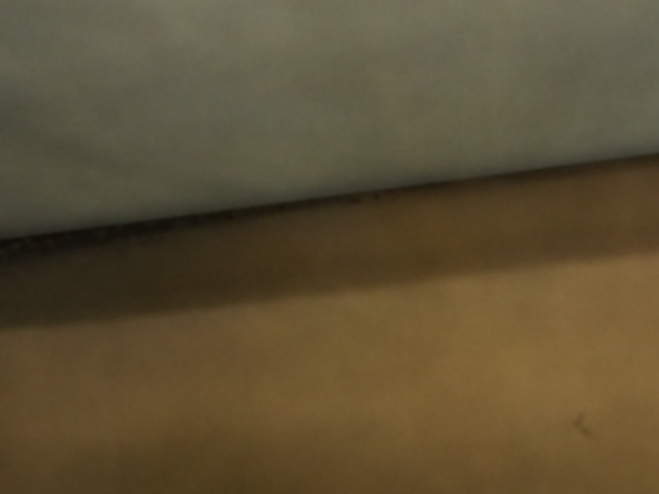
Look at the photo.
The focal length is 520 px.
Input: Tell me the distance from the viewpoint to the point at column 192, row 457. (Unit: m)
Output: 0.105 m
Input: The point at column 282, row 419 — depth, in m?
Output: 0.103 m
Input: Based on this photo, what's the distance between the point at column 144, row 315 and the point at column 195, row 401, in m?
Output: 0.020 m
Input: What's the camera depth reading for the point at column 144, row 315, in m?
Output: 0.112 m
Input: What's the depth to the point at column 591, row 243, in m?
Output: 0.093 m
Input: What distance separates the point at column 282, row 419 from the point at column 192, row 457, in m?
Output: 0.019 m
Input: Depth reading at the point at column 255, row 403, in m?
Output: 0.105 m
